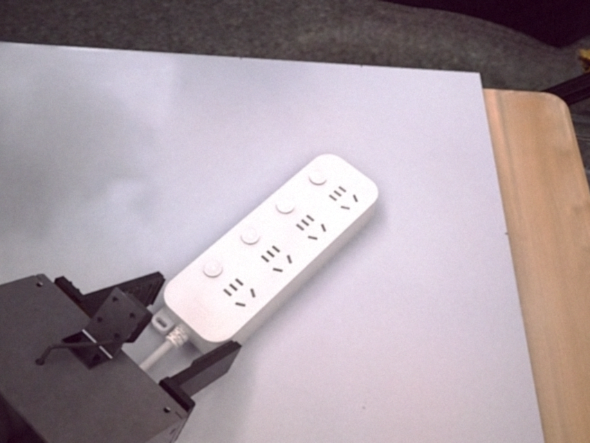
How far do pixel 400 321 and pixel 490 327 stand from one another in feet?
0.245

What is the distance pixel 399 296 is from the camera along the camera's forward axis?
1.908 feet

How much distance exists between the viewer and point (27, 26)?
164.5 cm

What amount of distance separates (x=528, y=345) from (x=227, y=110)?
0.352m

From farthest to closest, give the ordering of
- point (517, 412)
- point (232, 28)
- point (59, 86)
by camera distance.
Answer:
point (232, 28)
point (59, 86)
point (517, 412)

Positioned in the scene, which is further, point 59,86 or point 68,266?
point 59,86

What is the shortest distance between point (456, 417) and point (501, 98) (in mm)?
366

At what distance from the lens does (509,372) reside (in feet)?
1.804

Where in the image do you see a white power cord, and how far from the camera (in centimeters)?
(158, 353), 52.1 centimeters

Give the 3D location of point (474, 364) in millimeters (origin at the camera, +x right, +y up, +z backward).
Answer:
(143, -114, -552)

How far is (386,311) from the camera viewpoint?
57.4 centimetres

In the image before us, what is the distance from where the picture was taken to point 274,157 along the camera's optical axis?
655 mm

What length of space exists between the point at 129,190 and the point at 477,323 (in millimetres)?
322

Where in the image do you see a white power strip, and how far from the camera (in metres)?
(268,264), 0.556 metres

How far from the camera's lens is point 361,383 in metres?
0.538

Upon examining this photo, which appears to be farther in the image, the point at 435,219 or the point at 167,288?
the point at 435,219

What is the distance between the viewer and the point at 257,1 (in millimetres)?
1744

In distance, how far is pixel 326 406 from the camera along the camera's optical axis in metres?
0.526

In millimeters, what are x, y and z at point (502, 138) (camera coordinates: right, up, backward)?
(213, 85, -710)
